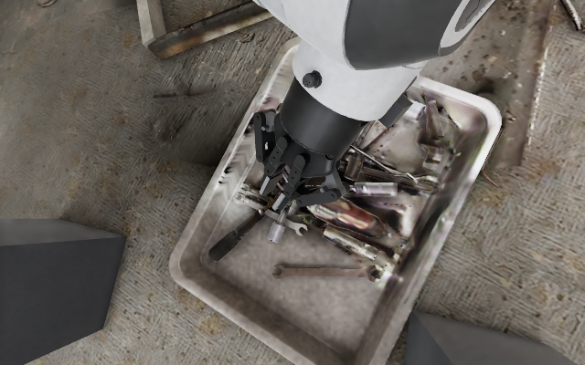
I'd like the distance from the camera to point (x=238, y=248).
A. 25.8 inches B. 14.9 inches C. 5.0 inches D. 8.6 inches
B
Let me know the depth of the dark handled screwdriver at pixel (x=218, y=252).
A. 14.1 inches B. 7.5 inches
A
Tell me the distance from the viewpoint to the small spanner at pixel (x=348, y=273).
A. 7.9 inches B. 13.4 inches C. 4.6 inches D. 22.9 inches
B
